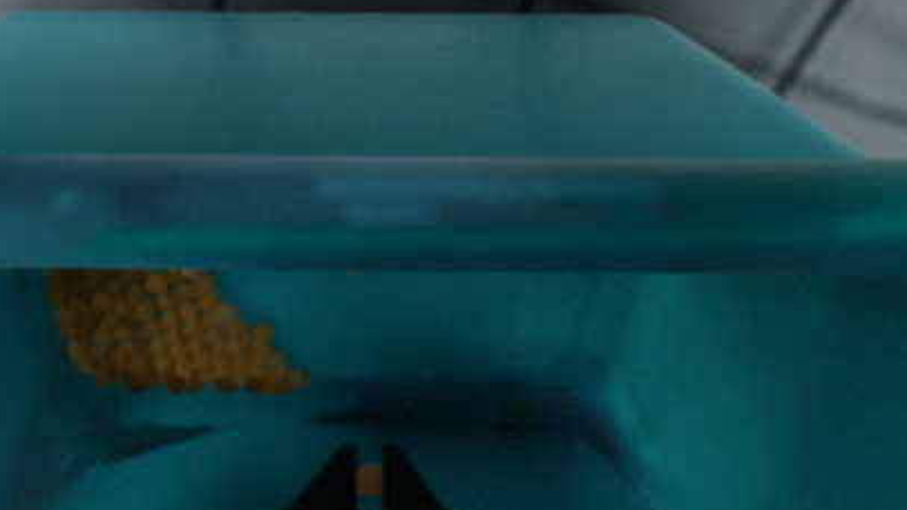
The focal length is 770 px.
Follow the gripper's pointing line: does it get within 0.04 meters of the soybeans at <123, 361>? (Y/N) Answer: N
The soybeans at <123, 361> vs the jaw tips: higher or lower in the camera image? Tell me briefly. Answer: In the camera image, the soybeans at <123, 361> appears higher than the jaw tips.
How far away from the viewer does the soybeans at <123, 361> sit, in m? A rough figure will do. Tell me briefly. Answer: Roughly 0.22 meters.
